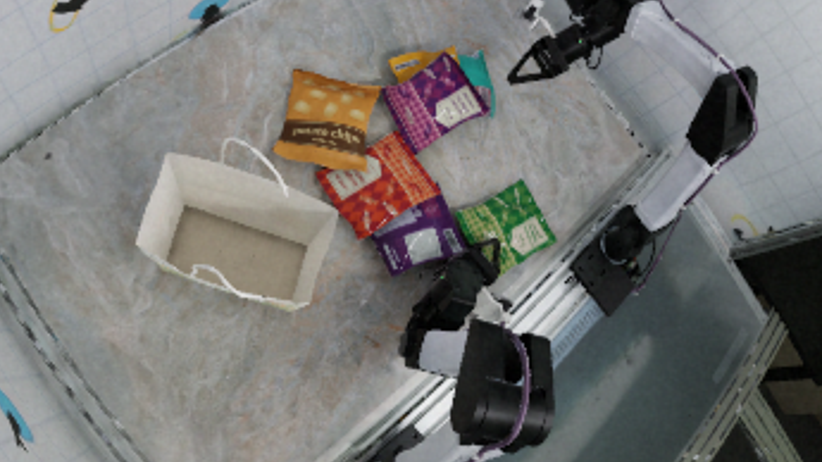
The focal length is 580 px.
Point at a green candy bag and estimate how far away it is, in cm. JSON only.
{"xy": [530, 232], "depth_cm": 102.5}
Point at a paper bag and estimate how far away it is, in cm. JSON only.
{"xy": [244, 239], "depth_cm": 88.6}
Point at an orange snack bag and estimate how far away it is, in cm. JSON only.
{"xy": [320, 122], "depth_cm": 94.5}
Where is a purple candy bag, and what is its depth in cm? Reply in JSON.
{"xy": [418, 236], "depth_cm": 94.1}
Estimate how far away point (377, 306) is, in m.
0.93
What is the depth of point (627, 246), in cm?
96.9
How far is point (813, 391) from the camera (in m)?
1.90
